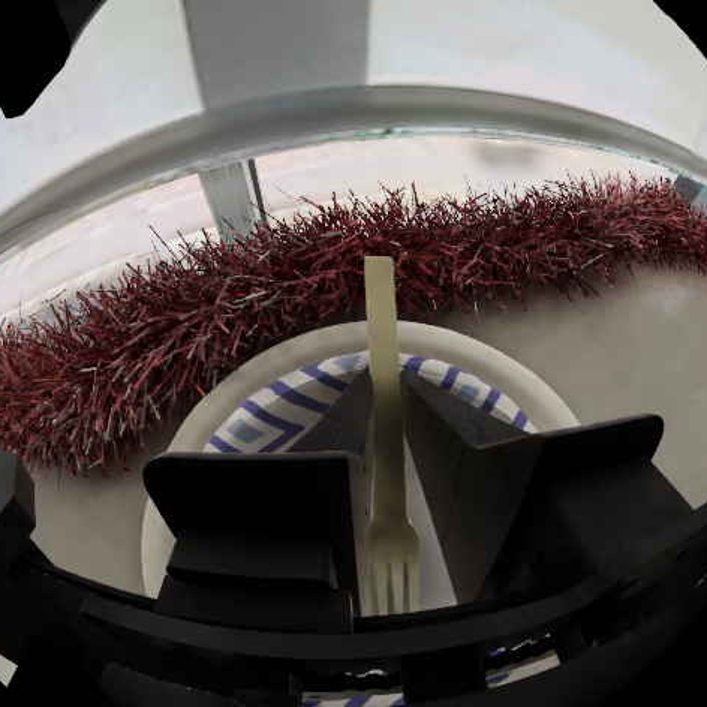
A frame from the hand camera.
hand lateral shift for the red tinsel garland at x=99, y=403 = left 128 mm
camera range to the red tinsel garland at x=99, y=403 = 120 mm
